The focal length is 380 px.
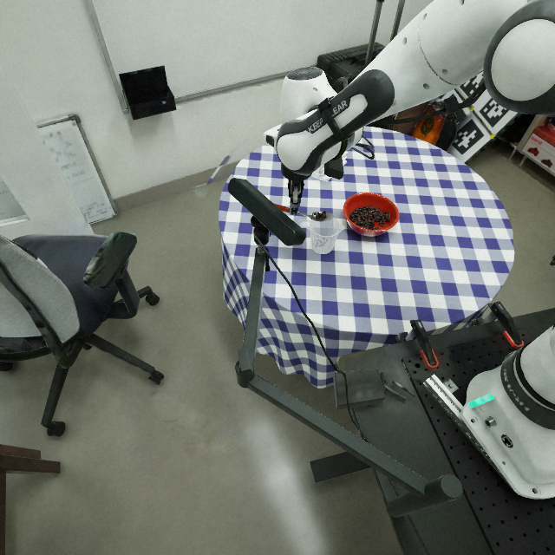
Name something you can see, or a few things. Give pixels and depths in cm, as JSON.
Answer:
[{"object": "office chair", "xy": [47, 303], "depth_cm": 104.4}, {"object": "red bowl", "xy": [360, 199], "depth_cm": 116.8}]

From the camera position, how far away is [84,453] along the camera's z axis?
1.447m

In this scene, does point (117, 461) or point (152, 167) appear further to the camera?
point (152, 167)

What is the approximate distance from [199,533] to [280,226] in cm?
121.7

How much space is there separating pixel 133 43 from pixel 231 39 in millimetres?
449

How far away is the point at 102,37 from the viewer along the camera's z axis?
1546 mm

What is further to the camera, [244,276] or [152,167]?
[152,167]

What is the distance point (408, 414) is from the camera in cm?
75.5

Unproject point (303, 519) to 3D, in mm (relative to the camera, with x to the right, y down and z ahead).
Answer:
(92, 847, 1331)

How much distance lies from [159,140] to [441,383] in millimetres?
1829

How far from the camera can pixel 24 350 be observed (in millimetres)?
1189

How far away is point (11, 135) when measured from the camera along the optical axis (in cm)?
142.4

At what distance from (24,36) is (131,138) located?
0.571 meters

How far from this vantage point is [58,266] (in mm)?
1375

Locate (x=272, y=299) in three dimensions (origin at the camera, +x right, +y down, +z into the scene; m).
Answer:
(-0.012, 0.058, 0.993)

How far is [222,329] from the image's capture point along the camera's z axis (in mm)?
1771

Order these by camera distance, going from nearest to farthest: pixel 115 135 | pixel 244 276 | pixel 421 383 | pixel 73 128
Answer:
pixel 421 383
pixel 244 276
pixel 73 128
pixel 115 135

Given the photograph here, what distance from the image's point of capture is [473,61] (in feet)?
1.525
